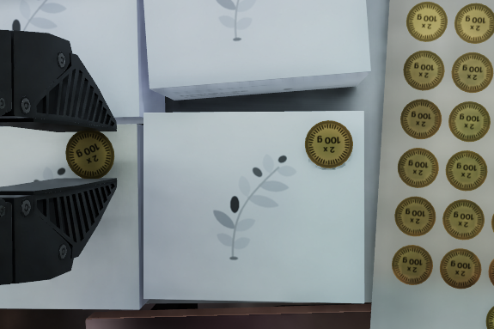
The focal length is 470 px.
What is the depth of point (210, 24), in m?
0.217
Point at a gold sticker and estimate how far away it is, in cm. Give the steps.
Location: (93, 161)
Edges: (66, 154), (114, 154)
Size in the image = 114 - 66 = 48 px
Actual size ≈ 2.1 cm
Distance = focal length · actual size / size in the image = 470 · 2.1 / 48 = 20.6 cm
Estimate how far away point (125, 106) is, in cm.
22.0
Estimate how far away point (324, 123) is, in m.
0.213
